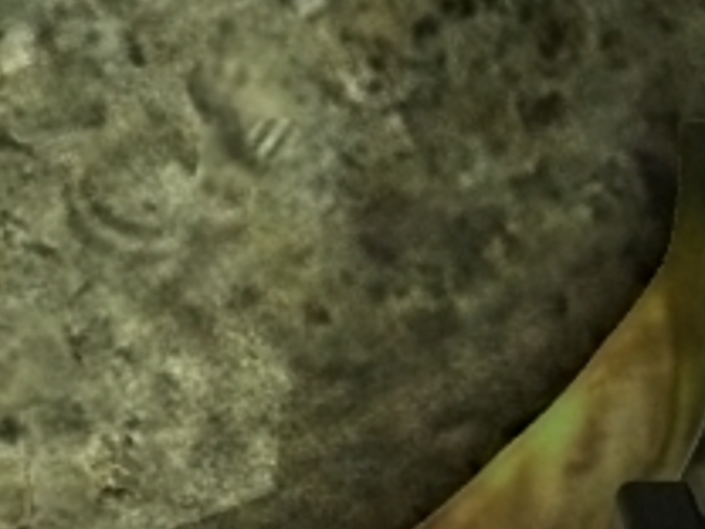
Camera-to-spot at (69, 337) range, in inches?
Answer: 12.3 inches
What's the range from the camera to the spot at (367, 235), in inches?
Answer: 11.8 inches
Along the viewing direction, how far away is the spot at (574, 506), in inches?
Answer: 11.1 inches
